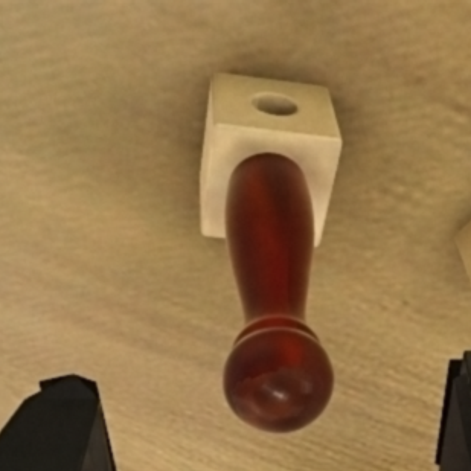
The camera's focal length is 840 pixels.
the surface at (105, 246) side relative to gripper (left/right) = left
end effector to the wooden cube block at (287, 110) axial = 9 centimeters
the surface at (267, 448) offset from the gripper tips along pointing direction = 11 centimeters
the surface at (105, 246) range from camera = 23 centimeters
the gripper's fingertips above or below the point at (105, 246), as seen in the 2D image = below
